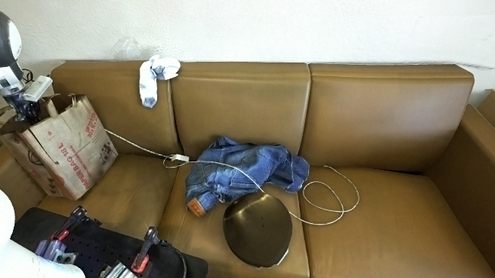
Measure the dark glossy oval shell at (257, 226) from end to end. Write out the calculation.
Actual size ≈ 27.0 cm
Endpoints: (257, 192), (257, 269)
Size in pixels = 269 - 192 = 77 px
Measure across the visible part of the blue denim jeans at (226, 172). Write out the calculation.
Actual size ≈ 48.2 cm
Endpoints: (184, 184), (293, 155)
Size in pixels = √((293 - 184)² + (184 - 155)²) = 113 px
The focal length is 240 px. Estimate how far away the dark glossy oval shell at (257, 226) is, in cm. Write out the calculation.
Distance from the camera = focal length · actual size / size in pixels = 240 · 27.0 / 77 = 84.2 cm
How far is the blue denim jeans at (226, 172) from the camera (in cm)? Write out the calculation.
Distance from the camera = focal length · actual size / size in pixels = 240 · 48.2 / 113 = 102.4 cm
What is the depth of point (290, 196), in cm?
102.5
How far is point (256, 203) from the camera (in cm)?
91.0
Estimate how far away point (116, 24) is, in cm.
102.7
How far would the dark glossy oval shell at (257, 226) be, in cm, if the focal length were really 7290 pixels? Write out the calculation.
Distance from the camera = focal length · actual size / size in pixels = 7290 · 27.0 / 77 = 2556.2 cm
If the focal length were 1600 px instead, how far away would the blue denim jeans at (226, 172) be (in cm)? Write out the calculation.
Distance from the camera = focal length · actual size / size in pixels = 1600 · 48.2 / 113 = 682.5 cm
